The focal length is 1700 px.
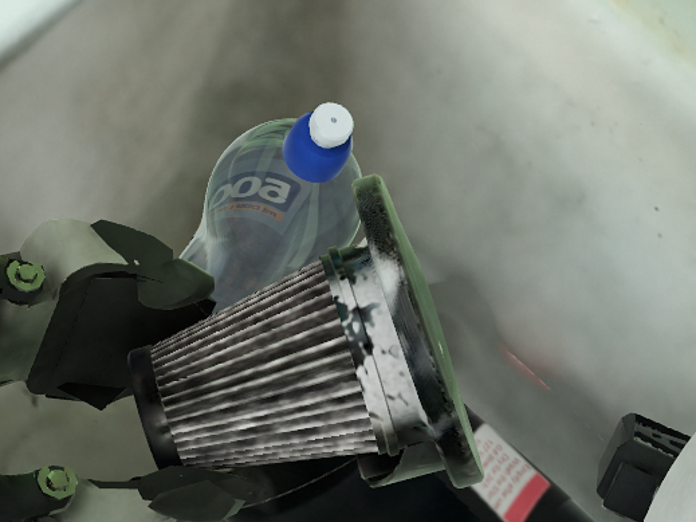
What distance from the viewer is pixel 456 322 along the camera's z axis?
79.7 cm

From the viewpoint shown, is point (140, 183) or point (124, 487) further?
point (140, 183)

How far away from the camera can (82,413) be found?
792 mm

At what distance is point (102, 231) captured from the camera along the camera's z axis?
1.321 feet

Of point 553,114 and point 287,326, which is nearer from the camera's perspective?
point 287,326

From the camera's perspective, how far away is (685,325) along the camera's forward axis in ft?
2.288

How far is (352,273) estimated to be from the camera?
1.307 feet

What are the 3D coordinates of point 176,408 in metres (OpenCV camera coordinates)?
(-0.040, 0.035, 0.397)

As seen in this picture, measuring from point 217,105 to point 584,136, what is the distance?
0.193m

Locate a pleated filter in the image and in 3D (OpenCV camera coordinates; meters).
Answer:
(208, 408), at (-0.033, 0.035, 0.396)

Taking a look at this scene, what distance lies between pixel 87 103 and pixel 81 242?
0.244 metres

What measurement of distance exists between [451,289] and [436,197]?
0.057 m

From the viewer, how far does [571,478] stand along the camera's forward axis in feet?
2.699

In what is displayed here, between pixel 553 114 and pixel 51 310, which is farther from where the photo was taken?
pixel 553 114

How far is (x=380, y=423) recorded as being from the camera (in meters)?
0.396

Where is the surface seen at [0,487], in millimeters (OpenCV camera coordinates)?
(-75, 49, 365)

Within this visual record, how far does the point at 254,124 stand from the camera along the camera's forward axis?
2.593 ft

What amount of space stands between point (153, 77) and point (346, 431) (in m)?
0.316
